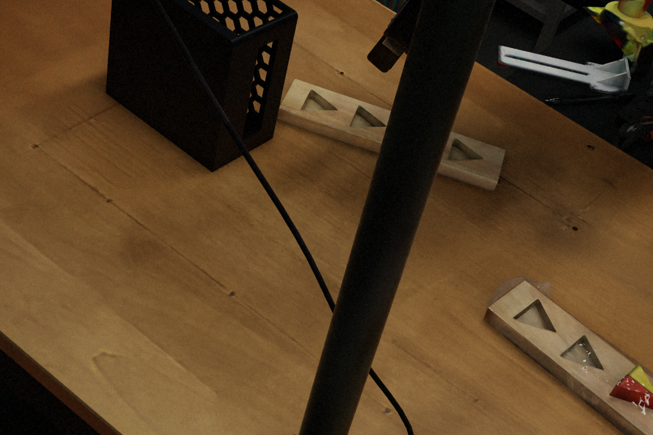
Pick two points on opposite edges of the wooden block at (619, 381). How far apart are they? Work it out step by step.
Physical size ≈ 5.3 cm
Endpoints: (595, 411), (637, 361)
Size in the image = √((637 - 595)² + (411 - 361)²) = 65 px
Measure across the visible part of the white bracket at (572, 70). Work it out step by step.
Physical size ≈ 16.5 cm
Endpoints: (498, 65), (629, 74)
Size in the image = √((629 - 498)² + (74 - 65)²) = 131 px
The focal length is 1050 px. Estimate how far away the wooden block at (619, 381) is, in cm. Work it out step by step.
Depth = focal length · physical size / size in the image = 1050 · 5.3 / 65 = 85.6 cm
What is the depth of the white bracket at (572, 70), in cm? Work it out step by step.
Depth = focal length · physical size / size in the image = 1050 · 16.5 / 131 = 132.3 cm
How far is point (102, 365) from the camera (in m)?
0.736
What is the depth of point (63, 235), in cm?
81.5
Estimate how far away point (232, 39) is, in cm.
81.7
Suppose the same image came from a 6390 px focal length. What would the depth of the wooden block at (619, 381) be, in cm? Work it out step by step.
Depth = focal length · physical size / size in the image = 6390 · 5.3 / 65 = 521.0 cm
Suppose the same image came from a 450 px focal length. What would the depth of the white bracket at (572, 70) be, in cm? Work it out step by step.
Depth = focal length · physical size / size in the image = 450 · 16.5 / 131 = 56.7 cm
